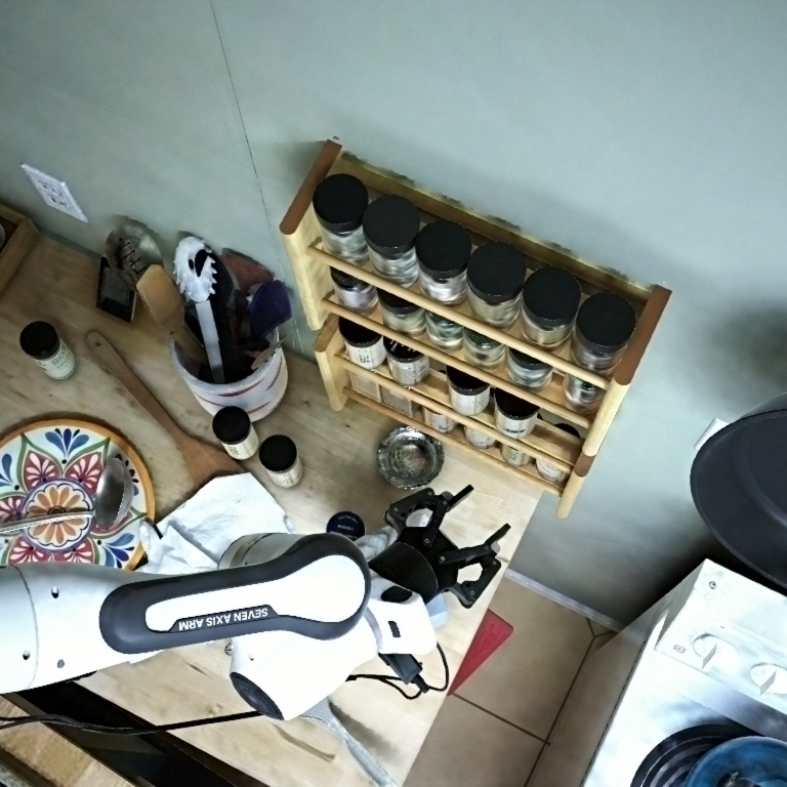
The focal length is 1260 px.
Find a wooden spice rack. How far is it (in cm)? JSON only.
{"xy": [316, 263], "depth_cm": 117.7}
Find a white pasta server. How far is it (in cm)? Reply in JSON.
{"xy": [205, 316], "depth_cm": 159.7}
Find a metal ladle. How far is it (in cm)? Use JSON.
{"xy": [109, 515], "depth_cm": 171.7}
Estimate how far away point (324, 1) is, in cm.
88.9
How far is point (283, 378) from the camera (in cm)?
172.8
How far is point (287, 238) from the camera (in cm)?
107.8
